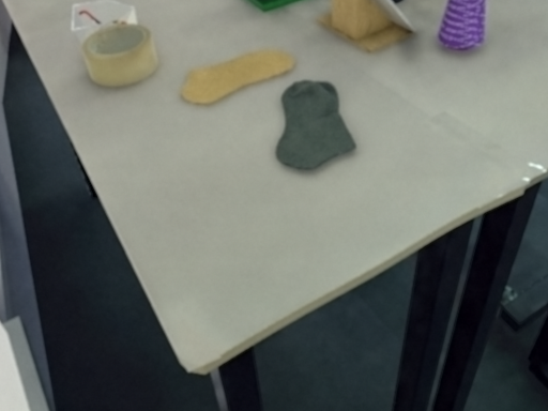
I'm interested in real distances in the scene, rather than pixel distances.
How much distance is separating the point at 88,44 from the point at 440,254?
1.875 ft

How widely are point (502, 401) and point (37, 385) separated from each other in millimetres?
939

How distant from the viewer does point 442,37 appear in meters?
0.773

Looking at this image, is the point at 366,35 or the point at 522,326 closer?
the point at 366,35

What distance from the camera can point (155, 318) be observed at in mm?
1410

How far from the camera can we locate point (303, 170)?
62.3 centimetres

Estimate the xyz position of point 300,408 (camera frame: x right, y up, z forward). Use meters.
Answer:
(0.053, -0.433, 1.243)

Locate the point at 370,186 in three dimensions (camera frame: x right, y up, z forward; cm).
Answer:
(10.5, 2.2, 60.0)

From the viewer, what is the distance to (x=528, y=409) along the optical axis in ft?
4.017

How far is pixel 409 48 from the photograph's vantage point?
31.24 inches

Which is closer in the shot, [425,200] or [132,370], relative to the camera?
[425,200]

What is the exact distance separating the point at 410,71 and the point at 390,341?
778mm

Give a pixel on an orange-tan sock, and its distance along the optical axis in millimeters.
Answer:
(203, 90), 741 millimeters

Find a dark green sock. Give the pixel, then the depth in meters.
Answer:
(303, 106), 0.699 meters

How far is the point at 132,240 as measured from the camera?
565 mm

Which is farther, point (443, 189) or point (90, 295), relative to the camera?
point (90, 295)

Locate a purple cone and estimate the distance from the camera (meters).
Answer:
(457, 33), 0.753 meters

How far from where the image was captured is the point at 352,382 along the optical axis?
1277 millimetres

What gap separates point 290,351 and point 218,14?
808mm

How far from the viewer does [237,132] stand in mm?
680

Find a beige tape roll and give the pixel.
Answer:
(121, 45)

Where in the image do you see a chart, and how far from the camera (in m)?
(370, 11), 0.791 m
